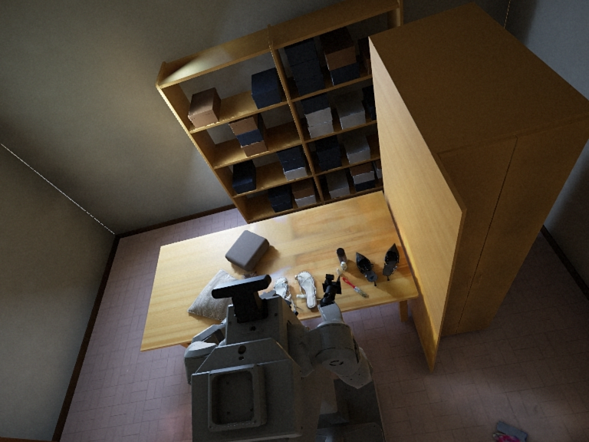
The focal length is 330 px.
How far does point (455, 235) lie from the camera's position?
3.082 ft

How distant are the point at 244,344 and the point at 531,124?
40.03 inches

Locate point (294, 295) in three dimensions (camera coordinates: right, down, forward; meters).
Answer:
(-0.002, 0.452, 2.008)

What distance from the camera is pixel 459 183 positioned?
3.509 feet

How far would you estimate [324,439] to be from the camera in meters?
1.798

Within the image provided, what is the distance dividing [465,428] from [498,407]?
9.71 inches

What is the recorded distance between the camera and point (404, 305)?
7.365 feet

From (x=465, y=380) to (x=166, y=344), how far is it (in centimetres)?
194.9

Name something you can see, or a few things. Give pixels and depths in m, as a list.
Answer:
- black high heel shoe (389, 257): 1.974 m
- white sandal (310, 298): 1.948 m
- grey rounded block (243, 249): 2.220 m

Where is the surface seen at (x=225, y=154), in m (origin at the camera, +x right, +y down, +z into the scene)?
(-0.606, -0.579, 2.873)

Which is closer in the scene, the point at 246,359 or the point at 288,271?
the point at 246,359

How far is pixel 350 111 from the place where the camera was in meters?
2.553

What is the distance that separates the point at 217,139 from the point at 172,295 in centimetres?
145.5

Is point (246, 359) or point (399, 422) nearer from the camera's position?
point (246, 359)

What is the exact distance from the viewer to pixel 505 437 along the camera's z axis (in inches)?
76.29

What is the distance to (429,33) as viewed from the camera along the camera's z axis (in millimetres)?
1369

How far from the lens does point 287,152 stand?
9.055 feet

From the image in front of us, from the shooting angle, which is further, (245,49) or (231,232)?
(231,232)
